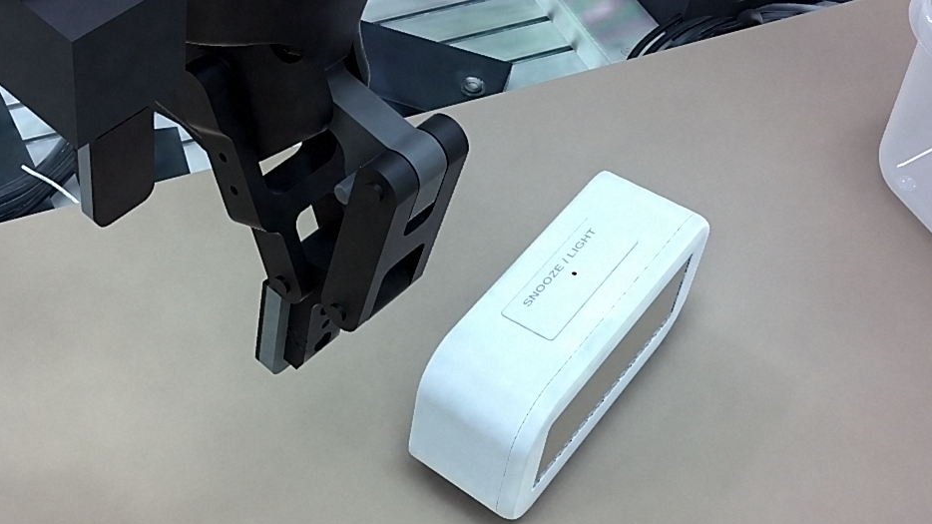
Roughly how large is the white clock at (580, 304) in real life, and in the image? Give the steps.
Real span ≈ 13.7 cm
Opposite edges: (444, 476), (665, 198)
Span in pixels = √((665 − 444)² + (476 − 198)²) = 355 px
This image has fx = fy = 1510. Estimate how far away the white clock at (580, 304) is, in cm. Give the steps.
Distance from the camera = focal length × real span ÷ span in pixels = 1510 × 13.7 ÷ 355 = 58.3 cm
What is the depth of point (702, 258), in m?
0.659
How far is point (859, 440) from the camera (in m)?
0.606
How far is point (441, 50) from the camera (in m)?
0.927
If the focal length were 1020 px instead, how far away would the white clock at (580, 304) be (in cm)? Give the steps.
Distance from the camera = focal length × real span ÷ span in pixels = 1020 × 13.7 ÷ 355 = 39.4 cm
